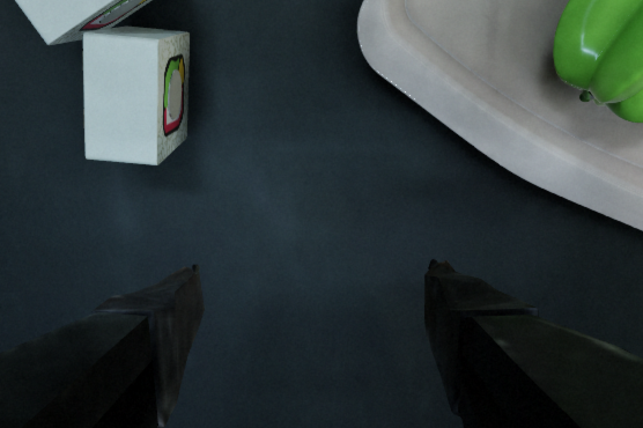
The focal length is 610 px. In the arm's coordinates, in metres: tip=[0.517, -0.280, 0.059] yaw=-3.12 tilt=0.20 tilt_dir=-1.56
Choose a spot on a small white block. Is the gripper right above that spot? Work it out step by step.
Small white block: at (128, 102)
Going straight down, the gripper lands at: (321, 178)
Gap right in the picture ≈ -0.053 m
Gap up in the picture ≈ 0.034 m
Picture right, in the arm's axes = (cos(yaw), sin(yaw)) = (cos(-3.12), sin(-3.12)) = (-1.000, -0.022)
Picture up, in the arm's axes = (-sin(yaw), cos(yaw)) = (0.022, -1.000)
Move = gap right · picture right + gap up · picture up = -0.053 · (-1.000, -0.022) + 0.034 · (0.022, -1.000) = (0.054, -0.033) m
New position = tip + move = (0.517, -0.280) + (0.054, -0.033) = (0.571, -0.313) m
Distance to move = √(0.054² + (-0.033)²) = 0.063 m
Lined up (within 0.02 m)? 0.063 ≥ 0.02, so no
